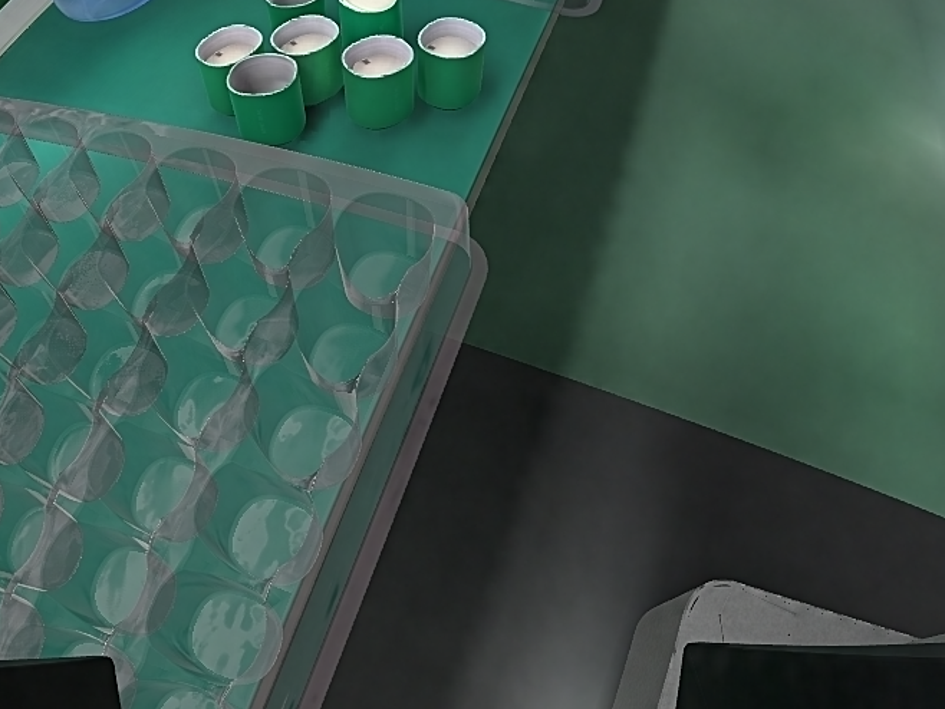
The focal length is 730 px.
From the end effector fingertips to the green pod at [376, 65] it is 27.9 cm.
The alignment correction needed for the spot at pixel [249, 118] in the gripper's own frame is 7.0 cm to the left and 14.9 cm up.
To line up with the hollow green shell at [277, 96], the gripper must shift left.
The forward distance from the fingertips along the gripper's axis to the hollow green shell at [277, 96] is 19.5 cm.
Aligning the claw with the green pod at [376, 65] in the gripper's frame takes 1.6 cm to the left and 17.6 cm up.
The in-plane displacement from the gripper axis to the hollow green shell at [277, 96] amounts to 5.6 cm to the left and 15.5 cm up.
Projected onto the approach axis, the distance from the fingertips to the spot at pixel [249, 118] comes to 20.4 cm.
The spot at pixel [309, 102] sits 28.6 cm from the gripper's fingertips.
